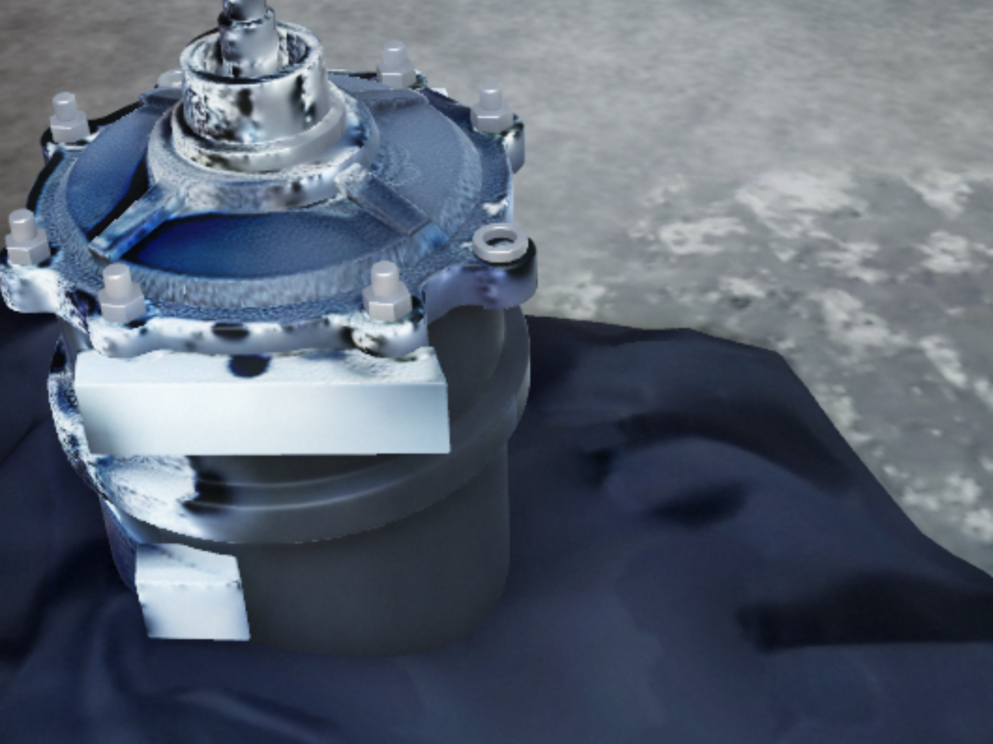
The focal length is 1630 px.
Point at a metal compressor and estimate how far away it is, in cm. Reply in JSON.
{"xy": [325, 503], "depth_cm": 44.0}
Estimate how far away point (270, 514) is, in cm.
44.0
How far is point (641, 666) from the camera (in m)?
0.502
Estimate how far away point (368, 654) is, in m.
0.489
